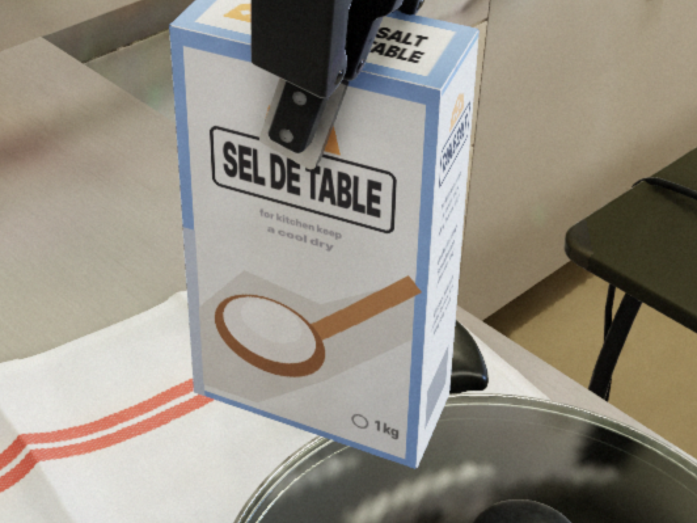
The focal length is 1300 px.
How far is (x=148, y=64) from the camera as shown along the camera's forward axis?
4.033 feet

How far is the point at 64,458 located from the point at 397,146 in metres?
0.37

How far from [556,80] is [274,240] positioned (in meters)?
1.38

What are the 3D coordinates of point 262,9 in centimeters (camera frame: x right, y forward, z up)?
(-2.5, 36.6, 7.2)

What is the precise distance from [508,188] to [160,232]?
3.357 feet

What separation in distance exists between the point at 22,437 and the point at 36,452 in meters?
0.01

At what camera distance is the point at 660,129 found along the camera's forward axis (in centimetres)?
214.6

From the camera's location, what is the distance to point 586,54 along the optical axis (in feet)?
5.97

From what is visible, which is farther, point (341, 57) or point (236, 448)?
point (236, 448)

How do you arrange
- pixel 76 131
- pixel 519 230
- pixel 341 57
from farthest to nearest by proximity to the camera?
pixel 519 230
pixel 76 131
pixel 341 57

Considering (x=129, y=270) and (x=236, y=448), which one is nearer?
(x=236, y=448)

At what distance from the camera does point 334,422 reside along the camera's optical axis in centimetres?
50.9

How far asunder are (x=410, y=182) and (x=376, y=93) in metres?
0.03

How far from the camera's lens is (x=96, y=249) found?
0.87 m

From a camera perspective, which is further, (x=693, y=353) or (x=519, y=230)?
(x=693, y=353)

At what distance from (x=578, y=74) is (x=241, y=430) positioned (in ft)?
3.96

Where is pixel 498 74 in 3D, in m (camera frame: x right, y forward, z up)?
(0.196, 1.679, 0.245)

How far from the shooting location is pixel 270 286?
482 mm

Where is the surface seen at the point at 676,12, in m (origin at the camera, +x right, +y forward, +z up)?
(0.510, 1.988, 0.386)

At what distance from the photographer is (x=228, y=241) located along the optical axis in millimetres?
478

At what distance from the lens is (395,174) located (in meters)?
0.43

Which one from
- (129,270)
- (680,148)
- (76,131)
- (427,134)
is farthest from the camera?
(680,148)

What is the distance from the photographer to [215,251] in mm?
484
